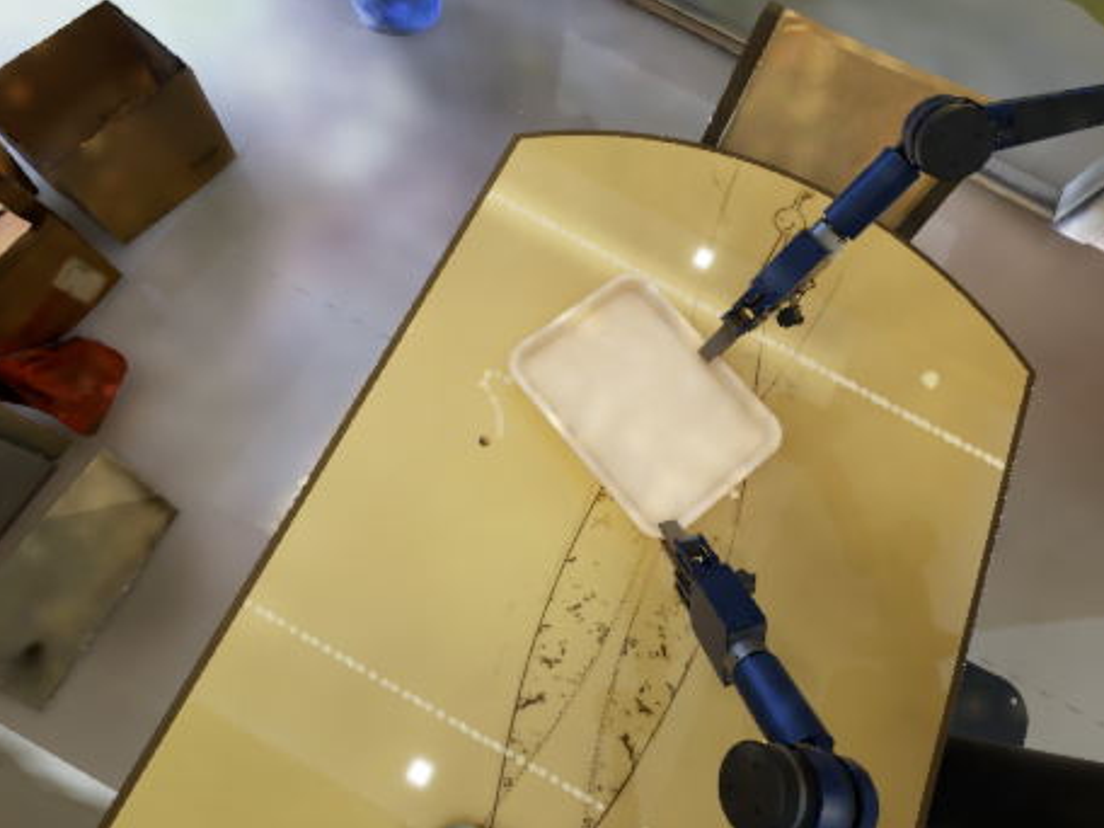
[request] width of the white tray seen at 691,432? Measure in centimetres. No need to be exact. Spell it out.
[reply] thirty centimetres
[request] Tell me the distance from the viewpoint to the open brown carton seen at 78,124. Measure in centimetres. No need to be exact. Spell it out.
[reply] one hundred seventy-one centimetres
[request] Which sits further from the lens, the brown carton seen at 15,303 or the white tray seen at 691,432?
[reply] the brown carton
[request] Estimate the true distance between the white tray seen at 691,432 and the open brown carton seen at 78,124. Measure in centimetres. No need to be exact. Spell it out.
[reply] one hundred eighty centimetres
